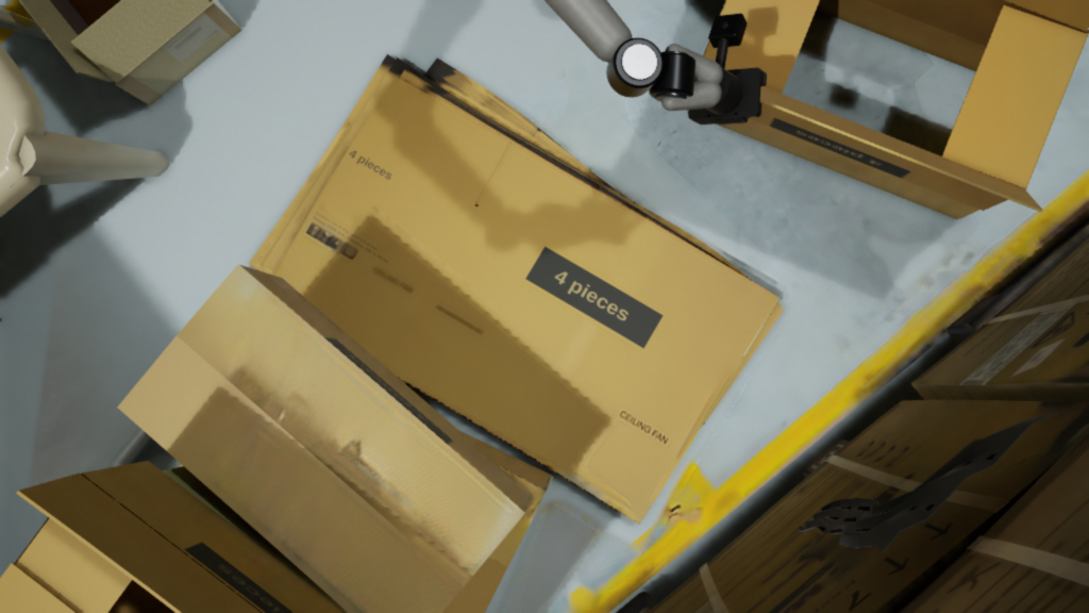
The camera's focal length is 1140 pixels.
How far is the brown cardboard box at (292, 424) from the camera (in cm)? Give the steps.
Real size ≈ 54.8 cm
Edge pixels: (182, 328), (469, 579)
Size in the image = √((469 - 182)² + (579 - 328)²) = 381 px
Distance from the camera = focal length · real size / size in the image = 1140 · 54.8 / 381 = 164.0 cm
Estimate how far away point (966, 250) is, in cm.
206.8
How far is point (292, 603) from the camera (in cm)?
146.4
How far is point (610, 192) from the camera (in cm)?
208.1
